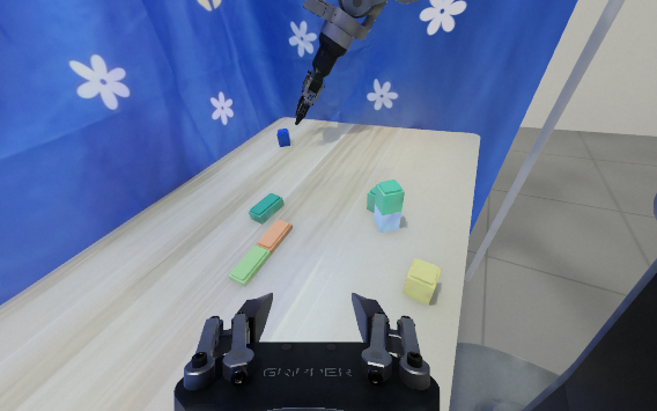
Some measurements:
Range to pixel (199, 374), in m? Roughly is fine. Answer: Approximately 0.08 metres.
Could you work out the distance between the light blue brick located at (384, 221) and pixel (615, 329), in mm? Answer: Approximately 253 millimetres.
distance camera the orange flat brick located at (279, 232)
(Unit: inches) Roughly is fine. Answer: Approximately 15 inches.
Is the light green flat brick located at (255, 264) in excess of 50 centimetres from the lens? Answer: Nope.
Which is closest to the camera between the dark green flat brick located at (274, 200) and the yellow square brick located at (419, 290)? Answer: The yellow square brick.
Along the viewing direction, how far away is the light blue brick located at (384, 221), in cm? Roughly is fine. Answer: Approximately 37 centimetres.
